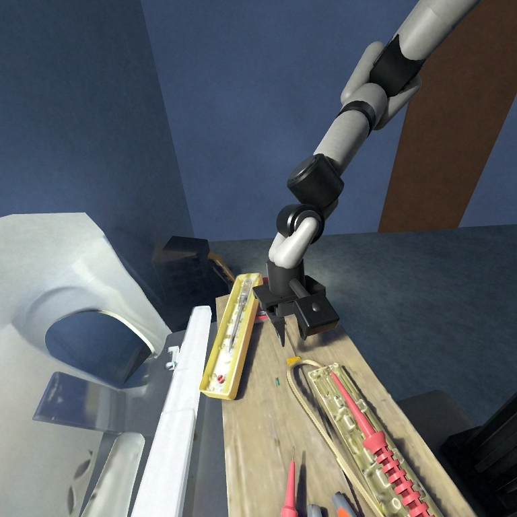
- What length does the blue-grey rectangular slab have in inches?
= 5.4
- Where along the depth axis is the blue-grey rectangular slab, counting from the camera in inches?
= 13.8
